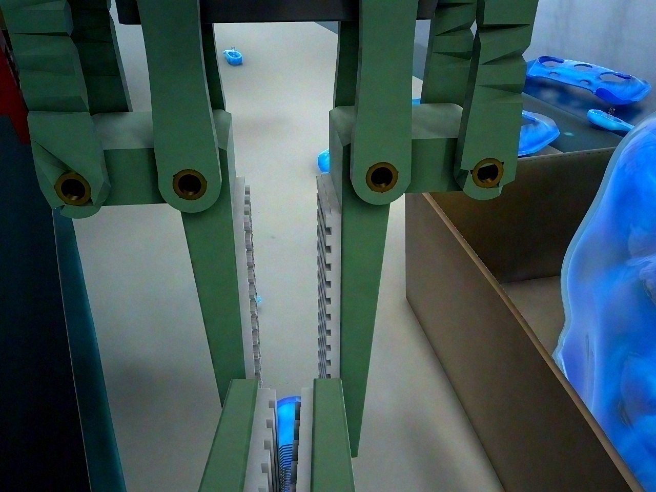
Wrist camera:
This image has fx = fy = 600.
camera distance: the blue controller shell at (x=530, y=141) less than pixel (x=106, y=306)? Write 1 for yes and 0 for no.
0
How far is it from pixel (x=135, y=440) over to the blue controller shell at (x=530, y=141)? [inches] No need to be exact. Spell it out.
sixteen inches
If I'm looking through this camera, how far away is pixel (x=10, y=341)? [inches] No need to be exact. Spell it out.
fifty-five inches
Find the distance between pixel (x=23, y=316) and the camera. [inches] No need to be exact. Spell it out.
fifty-eight inches
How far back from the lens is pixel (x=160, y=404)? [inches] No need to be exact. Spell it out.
eleven inches
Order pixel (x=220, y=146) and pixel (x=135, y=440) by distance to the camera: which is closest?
pixel (x=220, y=146)
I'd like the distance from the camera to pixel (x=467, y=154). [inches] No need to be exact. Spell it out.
four inches
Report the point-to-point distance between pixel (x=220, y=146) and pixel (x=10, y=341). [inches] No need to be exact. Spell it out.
fifty-nine inches
